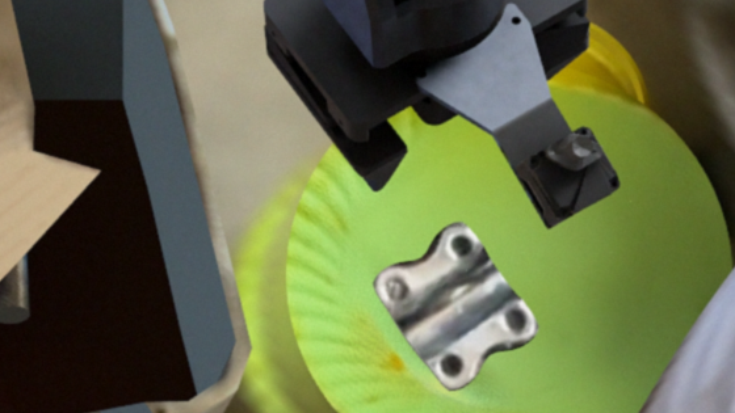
distance from camera to pixel (596, 43):
5.1 feet.
camera-to-pixel (418, 172) distance:
4.9 feet.
spatial distance pixel (596, 43) to pixel (702, 218):
0.3 feet.
distance camera to pixel (222, 397):
4.4 feet.
depth of pixel (386, 223):
4.9 feet.
real distance pixel (649, 272) to pixel (222, 397):
0.7 feet.
